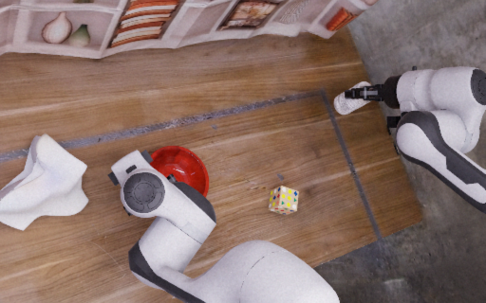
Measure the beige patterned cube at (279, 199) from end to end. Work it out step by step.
Actual span ~ 7.7 cm
Edge pixels: (269, 198), (297, 202)
Span in pixels = sqrt((297 - 269)**2 + (202 - 198)**2) = 28 px
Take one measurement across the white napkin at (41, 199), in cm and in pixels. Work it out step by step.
Actual span ~ 18.5 cm
Edge pixels: (22, 229), (70, 154)
Span in pixels = sqrt((70 - 22)**2 + (229 - 154)**2) = 89 px
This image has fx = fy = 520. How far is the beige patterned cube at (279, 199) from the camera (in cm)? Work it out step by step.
Depth = focal length * actual span / span in pixels = 520 * 7.7 / 28 = 143.0 cm
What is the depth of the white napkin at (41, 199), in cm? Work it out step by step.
Depth = focal length * actual span / span in pixels = 520 * 18.5 / 89 = 108.1 cm
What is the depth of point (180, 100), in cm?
136.2
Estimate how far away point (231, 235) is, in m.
1.313
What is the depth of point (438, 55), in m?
1.539
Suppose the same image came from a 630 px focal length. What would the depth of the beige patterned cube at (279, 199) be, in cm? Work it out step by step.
Depth = focal length * actual span / span in pixels = 630 * 7.7 / 28 = 173.2 cm
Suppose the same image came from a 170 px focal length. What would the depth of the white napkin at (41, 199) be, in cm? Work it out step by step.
Depth = focal length * actual span / span in pixels = 170 * 18.5 / 89 = 35.3 cm
